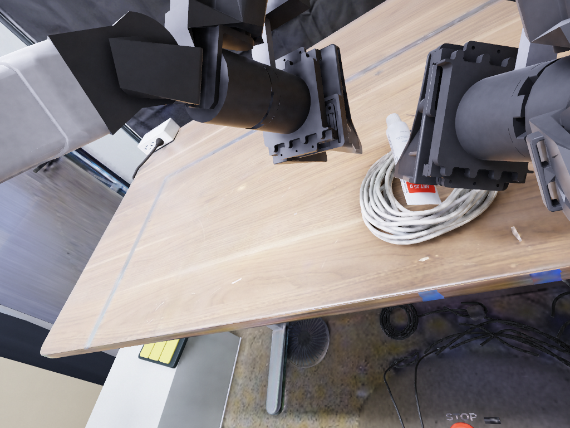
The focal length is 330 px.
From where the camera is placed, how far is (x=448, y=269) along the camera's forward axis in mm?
332

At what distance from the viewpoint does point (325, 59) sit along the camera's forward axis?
328 mm

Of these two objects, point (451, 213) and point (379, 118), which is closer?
point (451, 213)

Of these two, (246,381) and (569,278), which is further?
(246,381)

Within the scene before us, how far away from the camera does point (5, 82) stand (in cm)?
17.3

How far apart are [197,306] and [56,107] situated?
0.396 meters

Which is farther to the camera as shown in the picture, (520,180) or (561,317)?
(561,317)

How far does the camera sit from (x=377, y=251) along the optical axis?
0.392m

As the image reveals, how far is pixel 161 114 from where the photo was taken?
1.190 metres

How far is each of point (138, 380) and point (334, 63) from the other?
4.862ft

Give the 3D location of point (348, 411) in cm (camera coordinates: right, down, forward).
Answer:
(21.8, 67.4, 114.0)

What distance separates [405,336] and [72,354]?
982mm

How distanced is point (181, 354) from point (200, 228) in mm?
873

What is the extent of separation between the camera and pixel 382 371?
3.777 ft

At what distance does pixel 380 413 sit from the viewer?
1.080 meters

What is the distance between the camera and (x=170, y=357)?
51.06 inches

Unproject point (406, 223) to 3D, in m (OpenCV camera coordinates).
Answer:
(0.131, 0.010, 0.358)
